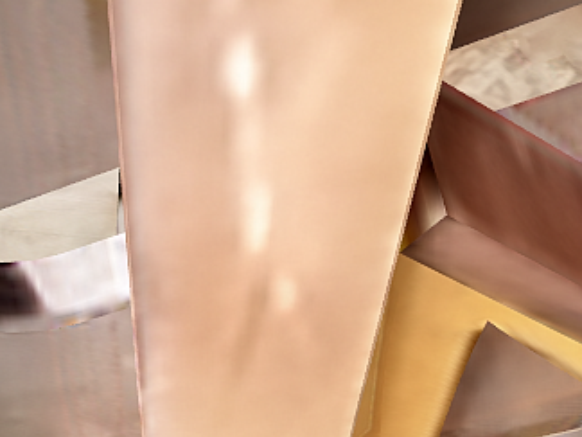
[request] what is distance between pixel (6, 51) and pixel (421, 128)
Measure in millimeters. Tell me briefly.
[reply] Roughly 67 mm in a straight line.
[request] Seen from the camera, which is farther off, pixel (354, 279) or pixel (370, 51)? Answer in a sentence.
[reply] My answer is pixel (354, 279).
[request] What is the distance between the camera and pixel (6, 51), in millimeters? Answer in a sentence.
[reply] It's 210 mm away.
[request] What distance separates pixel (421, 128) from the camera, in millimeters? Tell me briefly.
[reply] 174 mm from the camera.
